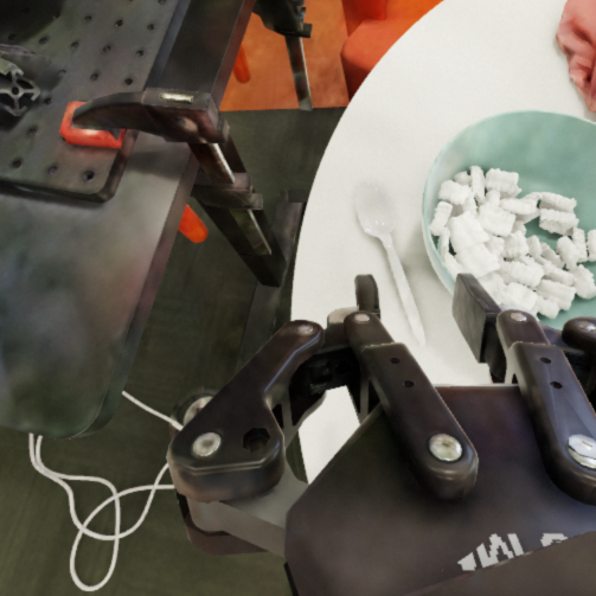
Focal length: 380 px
### How far does the white spoon located at x=378, y=206 lie from the point of view of this shot, in mm? Leave out the unit.
320

### How far away from the viewer does the point at x=570, y=360 sit, in mm? Leave out the unit.
110

### How far into the scene is the point at x=411, y=254, counting from the camera, in mm? Leave out the unit.
312

### Work out which of the point at x=531, y=260 and the point at x=151, y=539 is closer to the camera.
point at x=531, y=260

### Of the point at x=557, y=420 and the point at x=367, y=262, which lies nearer to the camera?
point at x=557, y=420

